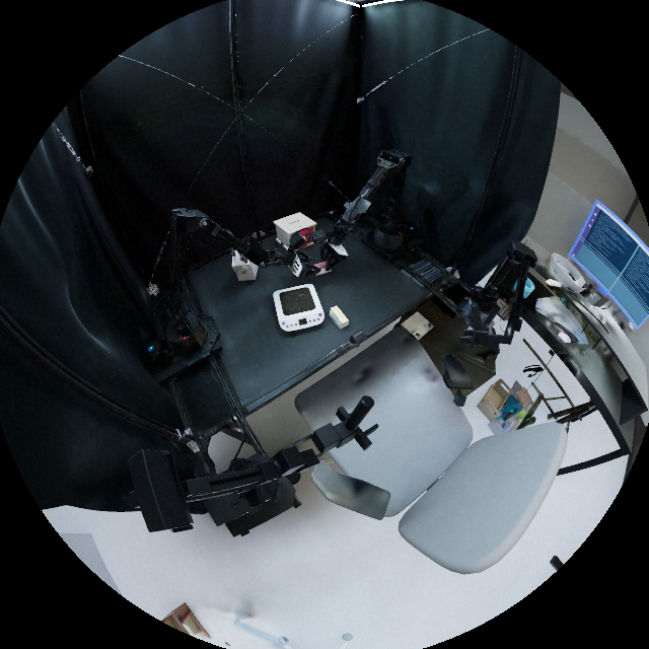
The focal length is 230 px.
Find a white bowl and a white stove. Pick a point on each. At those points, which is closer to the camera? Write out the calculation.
White bowl: pixel (569, 281), depth: about 61.5 cm
White stove: pixel (301, 307), depth: about 79.5 cm
Compare the depths: 61.5 < 79.5
Answer: white bowl
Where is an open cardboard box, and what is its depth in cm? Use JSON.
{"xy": [491, 397], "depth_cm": 135.4}
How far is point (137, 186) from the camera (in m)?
0.562
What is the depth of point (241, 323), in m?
0.795
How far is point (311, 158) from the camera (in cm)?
94.6
